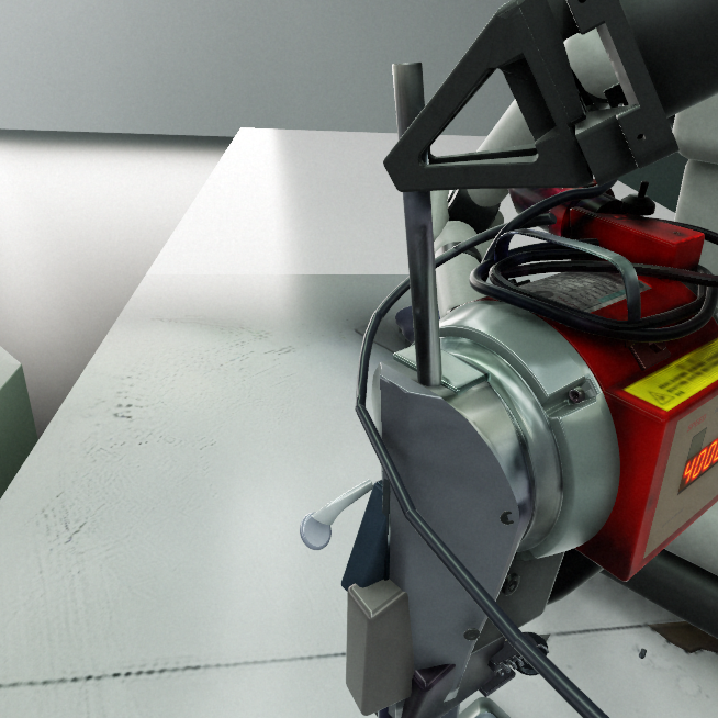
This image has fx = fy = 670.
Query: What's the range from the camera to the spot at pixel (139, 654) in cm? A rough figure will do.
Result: 78 centimetres
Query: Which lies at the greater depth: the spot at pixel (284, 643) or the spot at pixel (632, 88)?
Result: The spot at pixel (284, 643)
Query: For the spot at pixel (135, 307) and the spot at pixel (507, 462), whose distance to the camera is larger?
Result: The spot at pixel (135, 307)
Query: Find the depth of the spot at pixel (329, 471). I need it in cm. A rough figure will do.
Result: 106 centimetres
